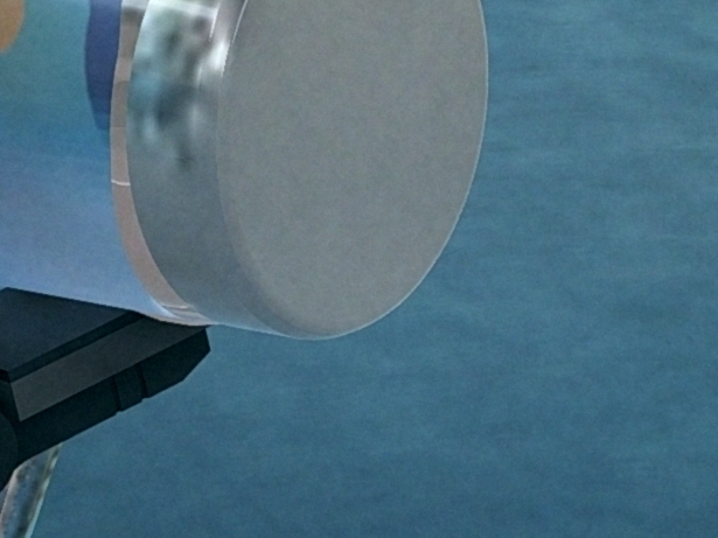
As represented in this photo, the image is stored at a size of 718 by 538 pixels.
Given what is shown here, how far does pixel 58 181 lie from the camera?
0.516 meters

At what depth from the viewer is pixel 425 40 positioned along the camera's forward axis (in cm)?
53.0

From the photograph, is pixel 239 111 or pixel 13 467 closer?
pixel 239 111

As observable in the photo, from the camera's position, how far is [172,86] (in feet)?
1.652

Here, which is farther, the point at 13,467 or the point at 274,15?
the point at 13,467

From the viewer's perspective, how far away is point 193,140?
19.76 inches

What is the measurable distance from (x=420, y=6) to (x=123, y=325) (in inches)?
2.17

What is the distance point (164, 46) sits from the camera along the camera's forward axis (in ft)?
1.656

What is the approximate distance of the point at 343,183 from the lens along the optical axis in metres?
0.521

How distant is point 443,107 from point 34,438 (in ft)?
0.210

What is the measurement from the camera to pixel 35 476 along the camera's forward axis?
0.636m

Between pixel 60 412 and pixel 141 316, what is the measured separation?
0.050 ft

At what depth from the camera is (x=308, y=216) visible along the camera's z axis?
1.693 ft

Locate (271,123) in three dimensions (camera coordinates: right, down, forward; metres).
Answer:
(-0.010, -0.016, 0.508)

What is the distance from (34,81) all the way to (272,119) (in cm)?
2.8

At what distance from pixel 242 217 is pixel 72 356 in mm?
46

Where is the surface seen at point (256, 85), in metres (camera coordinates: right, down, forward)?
(-0.011, -0.020, 0.505)

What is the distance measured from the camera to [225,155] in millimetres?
502

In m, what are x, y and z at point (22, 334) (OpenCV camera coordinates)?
(-0.040, 0.008, 0.548)

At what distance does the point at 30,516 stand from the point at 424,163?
0.418 ft
